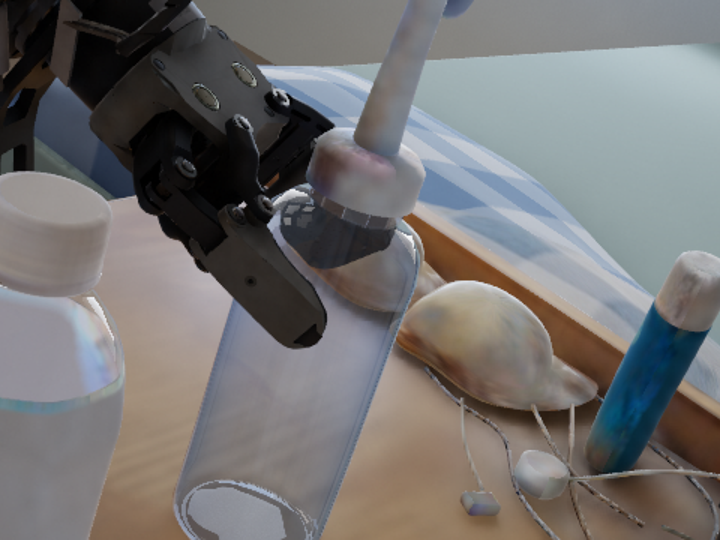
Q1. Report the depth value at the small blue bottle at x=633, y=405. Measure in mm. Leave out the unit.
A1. 637

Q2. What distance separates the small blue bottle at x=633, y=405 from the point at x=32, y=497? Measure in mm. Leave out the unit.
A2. 418

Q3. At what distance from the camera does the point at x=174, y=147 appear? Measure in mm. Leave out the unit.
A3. 420

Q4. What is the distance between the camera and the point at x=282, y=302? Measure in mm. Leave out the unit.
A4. 426

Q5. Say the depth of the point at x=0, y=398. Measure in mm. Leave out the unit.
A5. 270

